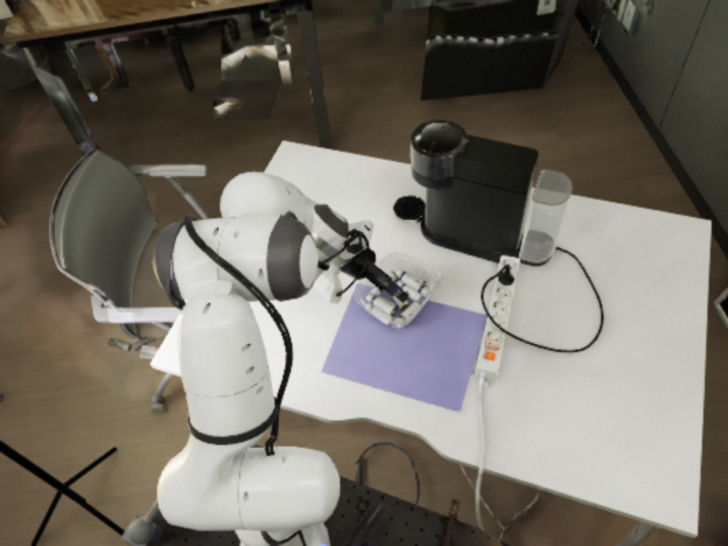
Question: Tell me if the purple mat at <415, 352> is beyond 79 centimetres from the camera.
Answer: Yes

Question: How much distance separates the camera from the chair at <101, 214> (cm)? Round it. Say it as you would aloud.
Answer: One hundred eighty-one centimetres

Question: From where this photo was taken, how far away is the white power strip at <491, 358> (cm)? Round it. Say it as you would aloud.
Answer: One hundred forty centimetres

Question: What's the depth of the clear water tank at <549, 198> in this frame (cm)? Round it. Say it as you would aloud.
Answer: One hundred forty centimetres

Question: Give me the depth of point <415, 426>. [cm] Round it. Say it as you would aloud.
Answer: One hundred thirty-five centimetres

